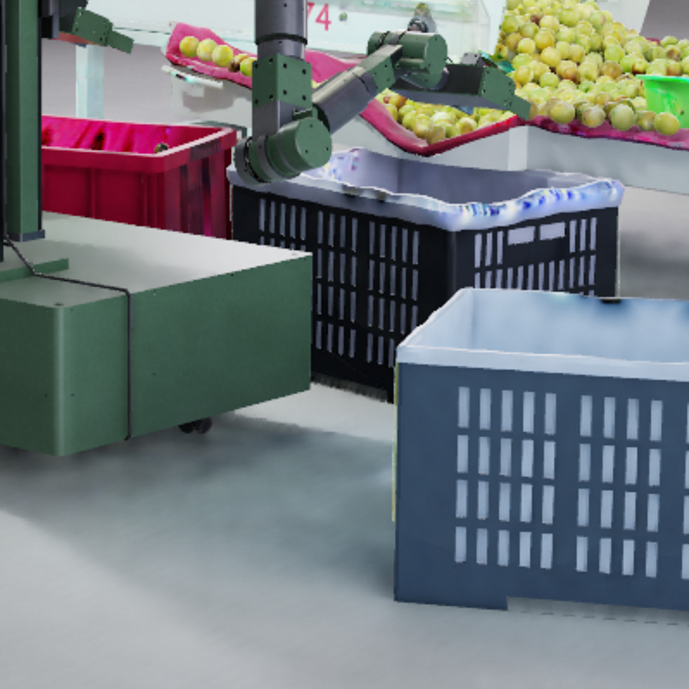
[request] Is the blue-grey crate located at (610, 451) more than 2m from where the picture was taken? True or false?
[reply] true
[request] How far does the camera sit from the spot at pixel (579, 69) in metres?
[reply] 5.54
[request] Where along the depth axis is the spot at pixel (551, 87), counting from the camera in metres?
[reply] 5.46
